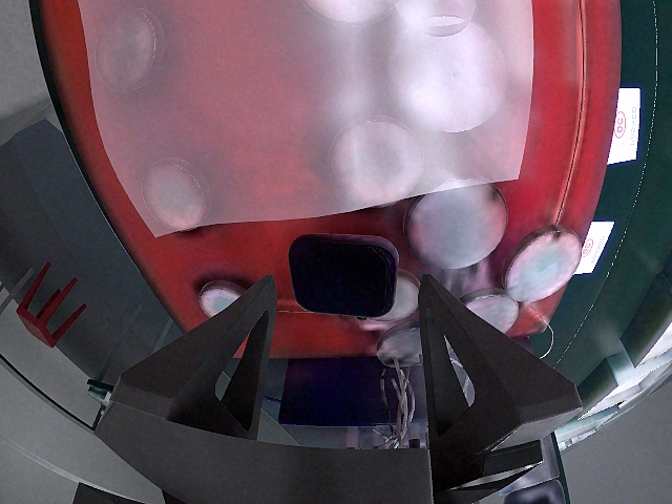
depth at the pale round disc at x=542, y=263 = 12 cm
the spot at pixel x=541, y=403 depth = 4 cm
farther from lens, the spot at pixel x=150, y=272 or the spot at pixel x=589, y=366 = the spot at pixel x=589, y=366
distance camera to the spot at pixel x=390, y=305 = 12 cm
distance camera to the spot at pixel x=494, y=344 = 6 cm
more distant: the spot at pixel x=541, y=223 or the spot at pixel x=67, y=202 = the spot at pixel x=67, y=202
